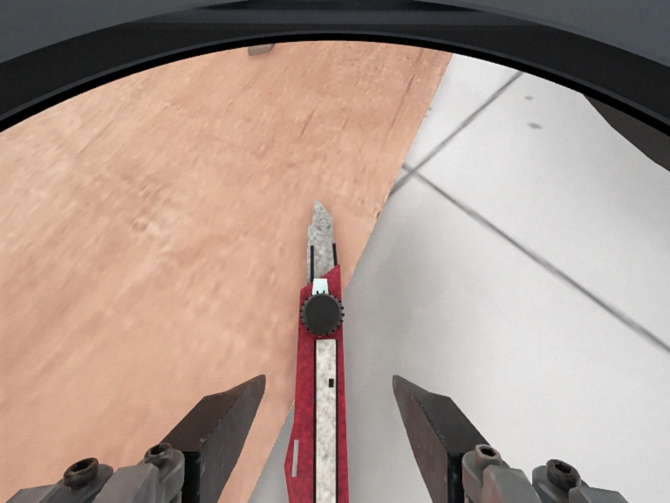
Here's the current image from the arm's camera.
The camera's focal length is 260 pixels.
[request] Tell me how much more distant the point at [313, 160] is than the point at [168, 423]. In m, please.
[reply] 0.075 metres
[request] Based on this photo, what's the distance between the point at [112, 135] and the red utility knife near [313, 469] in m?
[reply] 0.298 metres
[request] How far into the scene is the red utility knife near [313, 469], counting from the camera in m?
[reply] 0.127 metres
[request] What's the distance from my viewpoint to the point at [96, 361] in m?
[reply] 0.157 metres
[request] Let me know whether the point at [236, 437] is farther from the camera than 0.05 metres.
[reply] Yes
